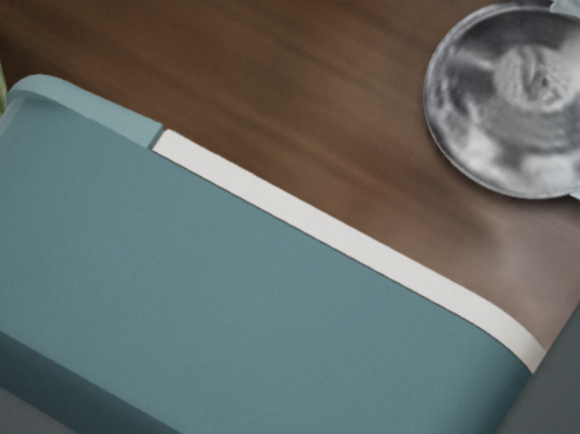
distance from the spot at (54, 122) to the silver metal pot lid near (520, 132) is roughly 23.6 cm
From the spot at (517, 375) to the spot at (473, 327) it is 2.3 cm.
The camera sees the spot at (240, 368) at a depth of 72.7 cm.
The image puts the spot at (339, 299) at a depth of 73.6 cm.
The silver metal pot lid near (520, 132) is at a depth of 91.5 cm.
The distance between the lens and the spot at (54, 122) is 76.2 cm.
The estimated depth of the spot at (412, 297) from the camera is 73.7 cm.
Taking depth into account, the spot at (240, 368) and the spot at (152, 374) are 2.9 cm apart.
